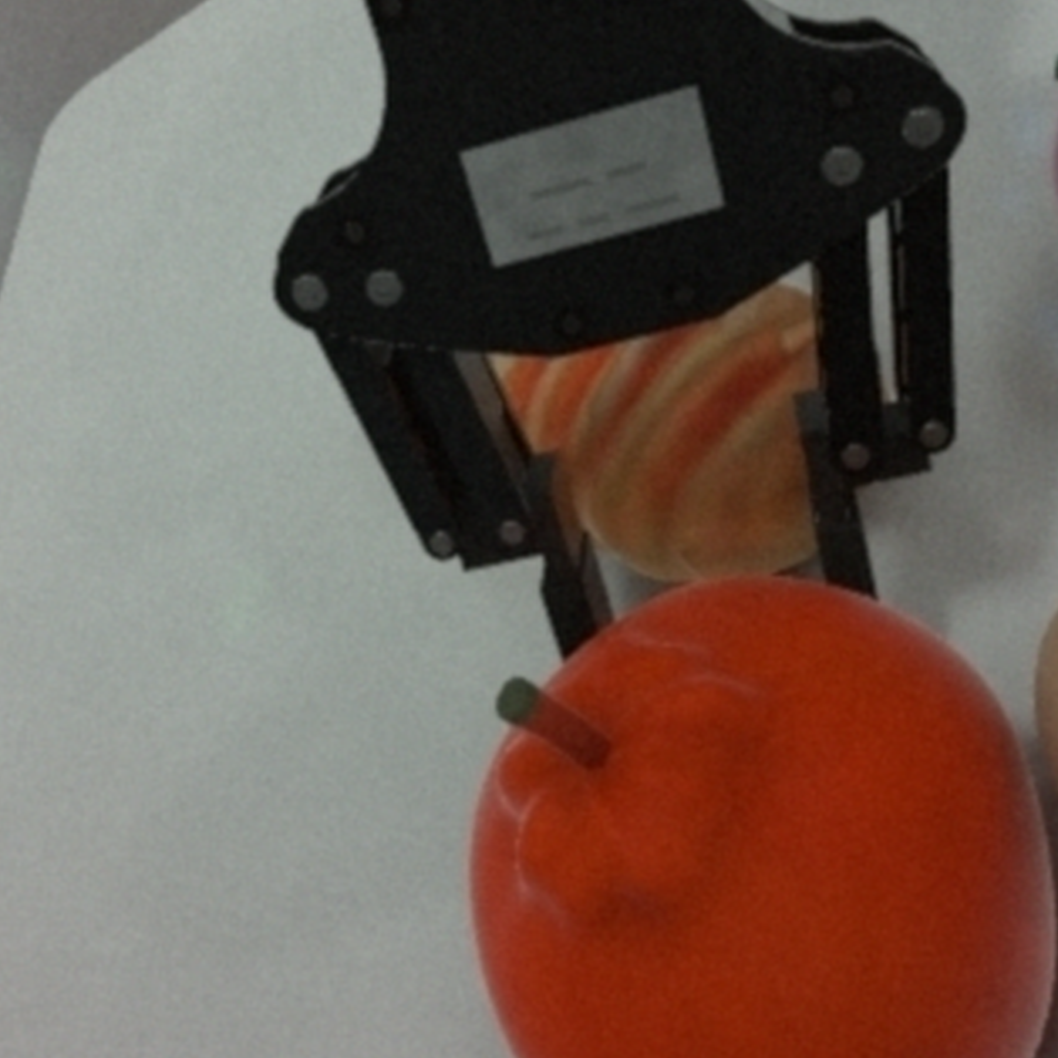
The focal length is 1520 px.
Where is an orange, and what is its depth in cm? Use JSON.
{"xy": [776, 897], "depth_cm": 17.2}
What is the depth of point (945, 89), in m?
0.180
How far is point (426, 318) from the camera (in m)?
0.202
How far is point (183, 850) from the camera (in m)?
0.334
